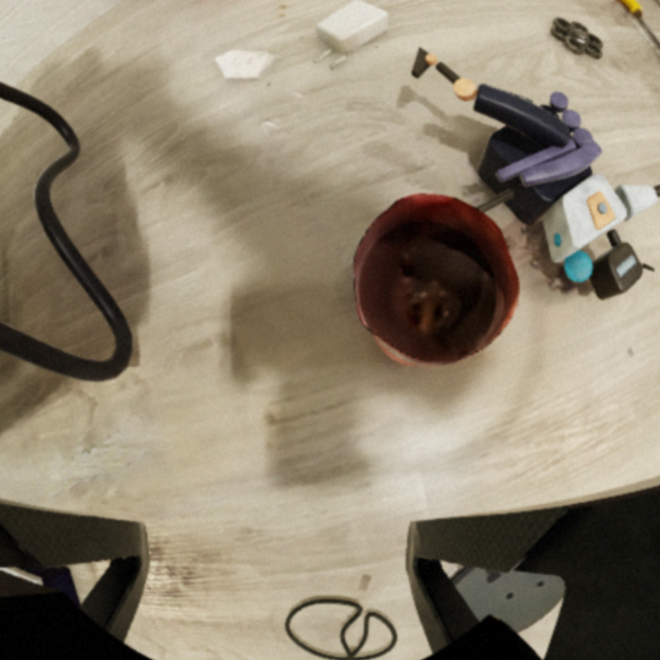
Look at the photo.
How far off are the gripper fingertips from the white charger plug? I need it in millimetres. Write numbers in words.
three hundred eighty-four millimetres
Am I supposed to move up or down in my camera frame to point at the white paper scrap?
up
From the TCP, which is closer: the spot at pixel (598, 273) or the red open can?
the red open can
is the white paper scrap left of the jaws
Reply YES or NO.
YES
